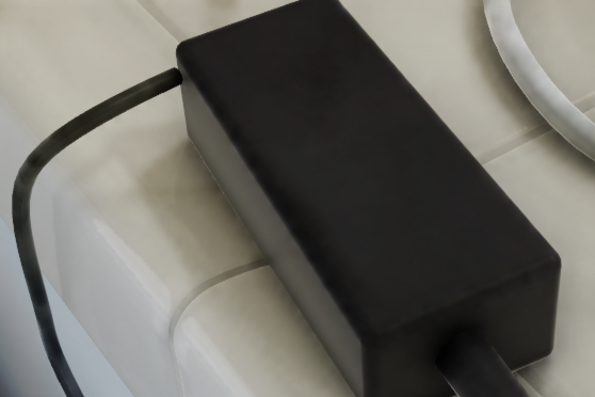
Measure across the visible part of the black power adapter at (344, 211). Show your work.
Physical size ≈ 5.2 cm
Edge pixels: (267, 263), (457, 137)
Size in the image = √((457 − 267)² + (263 − 137)²) = 228 px
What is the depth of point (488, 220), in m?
0.299
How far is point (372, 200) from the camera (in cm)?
30.5
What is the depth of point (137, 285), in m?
0.335
